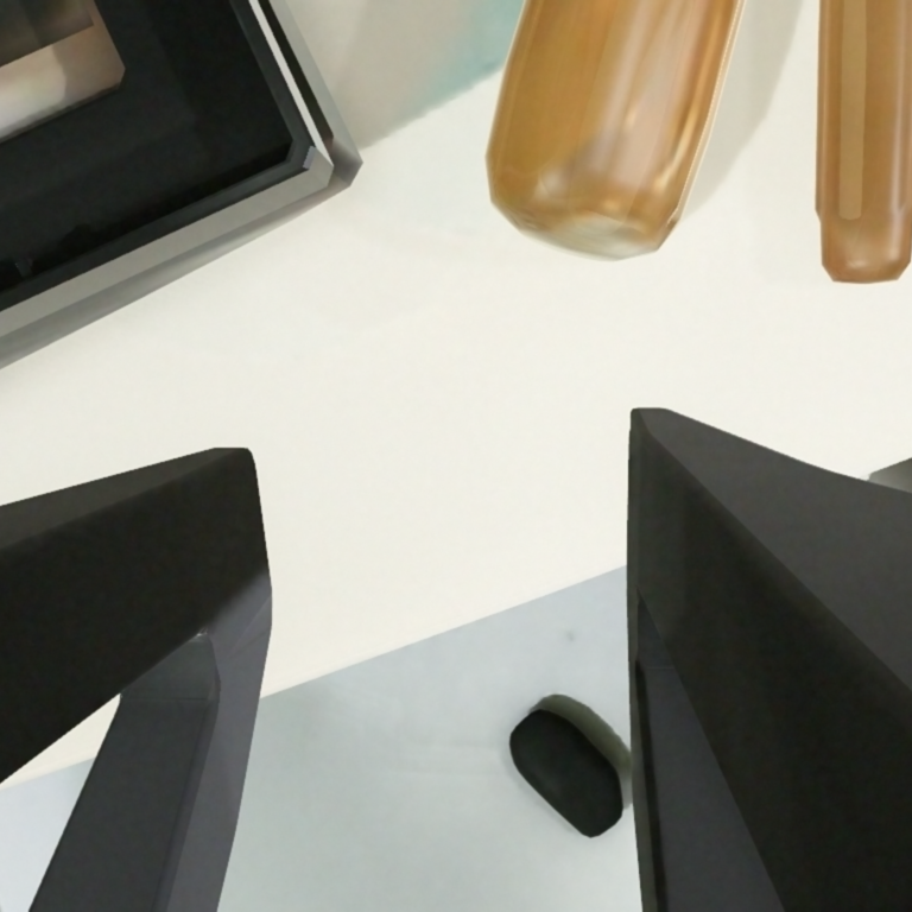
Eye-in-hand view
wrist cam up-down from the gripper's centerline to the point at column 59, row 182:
Up 9 mm
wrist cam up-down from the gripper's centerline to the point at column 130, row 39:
Up 22 mm
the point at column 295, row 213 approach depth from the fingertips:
81 mm
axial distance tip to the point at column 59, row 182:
49 mm
